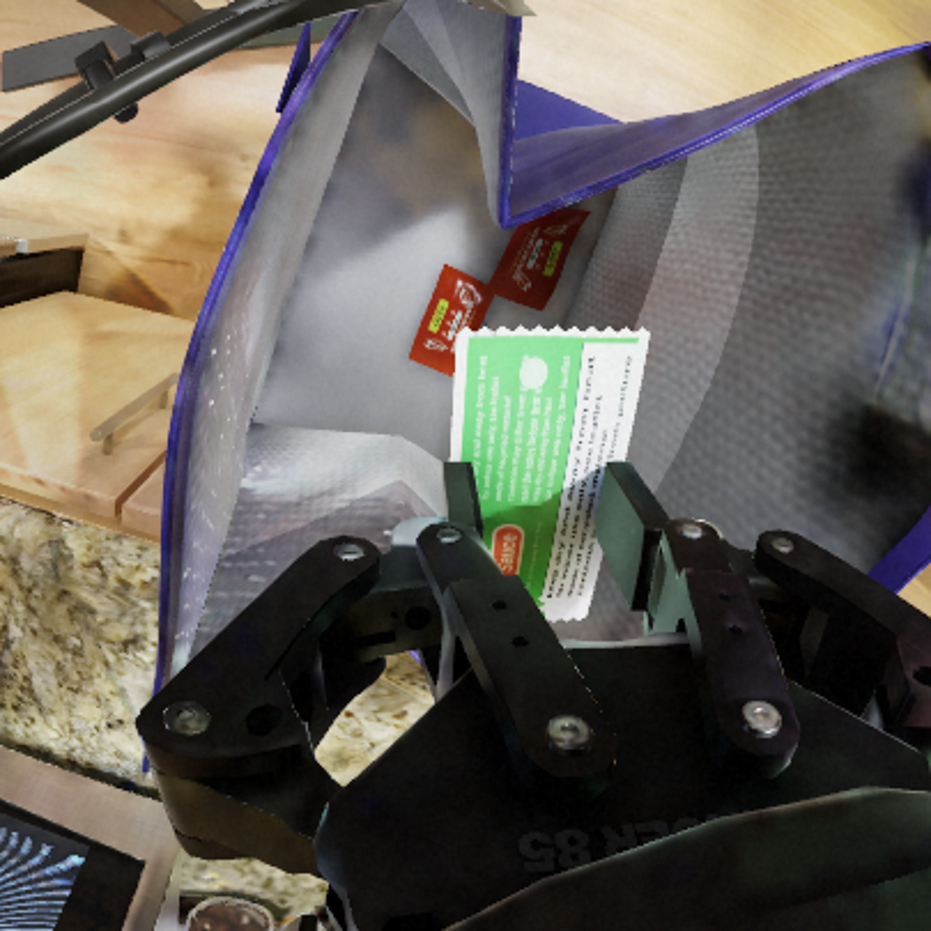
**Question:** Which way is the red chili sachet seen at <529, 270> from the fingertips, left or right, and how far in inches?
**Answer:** right by 2.3

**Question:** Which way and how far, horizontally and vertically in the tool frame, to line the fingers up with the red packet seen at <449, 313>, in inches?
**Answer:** left by 0.1 / down by 0.7

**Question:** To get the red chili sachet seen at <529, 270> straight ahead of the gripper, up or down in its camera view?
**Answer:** up

